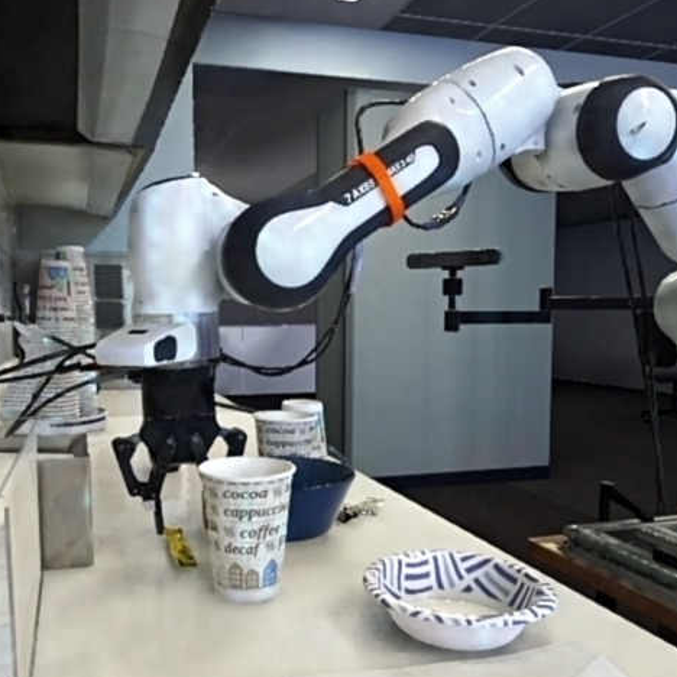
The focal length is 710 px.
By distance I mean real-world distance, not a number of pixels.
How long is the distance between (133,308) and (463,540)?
443mm

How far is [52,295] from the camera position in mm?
1374

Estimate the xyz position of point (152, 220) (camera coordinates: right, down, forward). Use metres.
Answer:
(-0.178, -0.110, 0.655)

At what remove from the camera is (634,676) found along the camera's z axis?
0.52m

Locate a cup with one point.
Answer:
(242, 504)

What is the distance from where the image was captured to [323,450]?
1075 millimetres

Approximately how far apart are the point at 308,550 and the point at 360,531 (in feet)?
0.30

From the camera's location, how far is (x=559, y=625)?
595 mm

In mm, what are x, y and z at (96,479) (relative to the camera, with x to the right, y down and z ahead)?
(-373, 216, 1034)

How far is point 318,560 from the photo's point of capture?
0.72 metres

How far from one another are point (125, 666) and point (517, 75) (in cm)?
65.4

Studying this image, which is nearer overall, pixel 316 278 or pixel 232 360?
pixel 316 278

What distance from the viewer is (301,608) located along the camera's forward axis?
1.981 feet

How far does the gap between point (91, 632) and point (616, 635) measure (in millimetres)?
417

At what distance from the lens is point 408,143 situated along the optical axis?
0.67 m

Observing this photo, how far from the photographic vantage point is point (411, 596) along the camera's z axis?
62.4 centimetres
